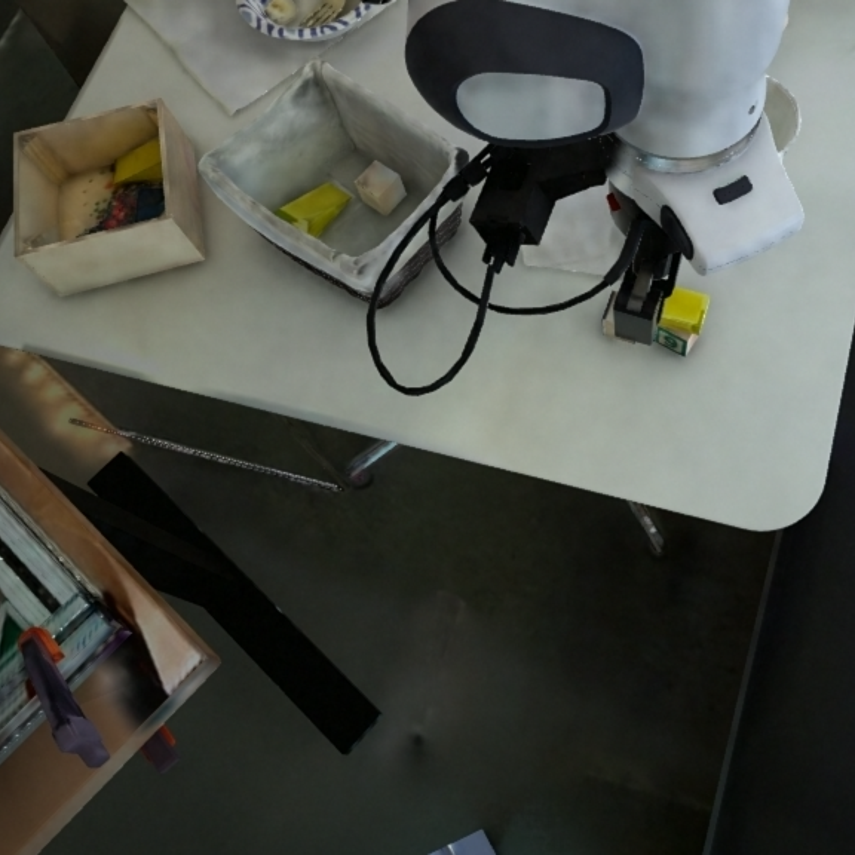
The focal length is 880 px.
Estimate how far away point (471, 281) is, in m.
0.763
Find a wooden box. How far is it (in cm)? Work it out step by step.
Location: (80, 156)
Opposite edges: (83, 116), (122, 280)
Size in the image = sqrt((122 - 83)^2 + (280 - 116)^2) = 169 px
True size: about 14.6 cm
Distance from the camera = focal length * true size / size in the image = 880 * 14.6 / 169 = 76.0 cm
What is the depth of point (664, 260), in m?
0.558
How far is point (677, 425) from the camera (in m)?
0.703
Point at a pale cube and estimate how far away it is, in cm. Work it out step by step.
Location: (382, 192)
Opposite edges: (365, 172), (397, 204)
Size in the image = sqrt((397 - 365)^2 + (204 - 172)^2) = 45 px
True size: about 3.8 cm
Distance from the camera = focal length * true size / size in the image = 880 * 3.8 / 45 = 74.3 cm
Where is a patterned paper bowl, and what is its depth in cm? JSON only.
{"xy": [281, 31], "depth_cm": 82.5}
